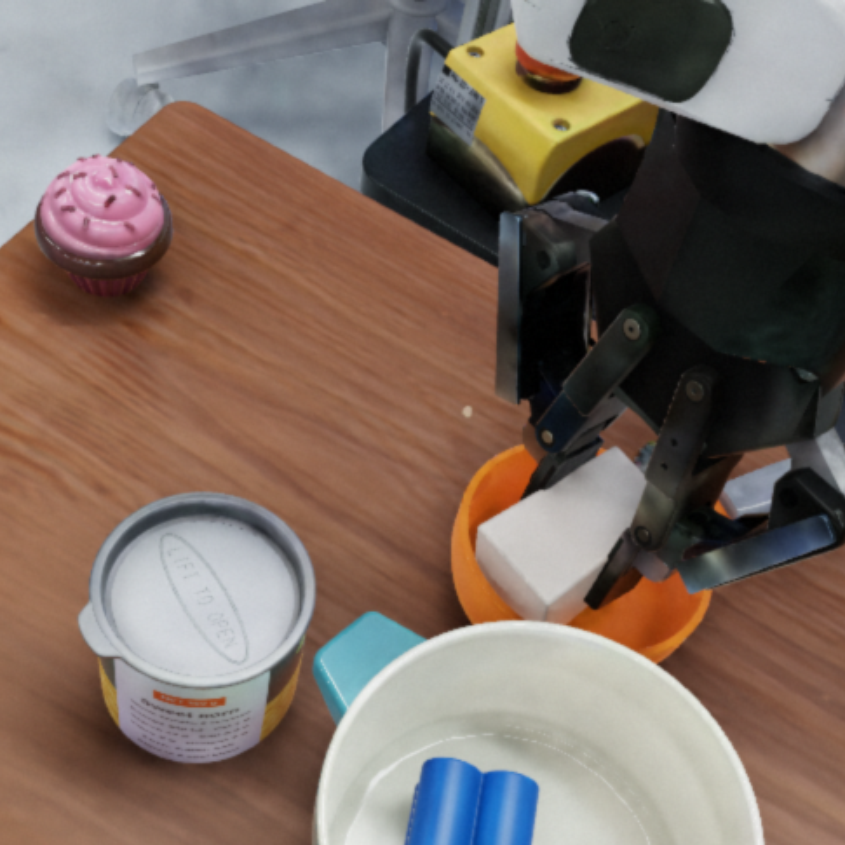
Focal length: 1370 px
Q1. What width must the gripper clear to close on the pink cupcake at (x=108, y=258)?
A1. Roughly 4.6 centimeters

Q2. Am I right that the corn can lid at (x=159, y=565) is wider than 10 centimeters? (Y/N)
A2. N

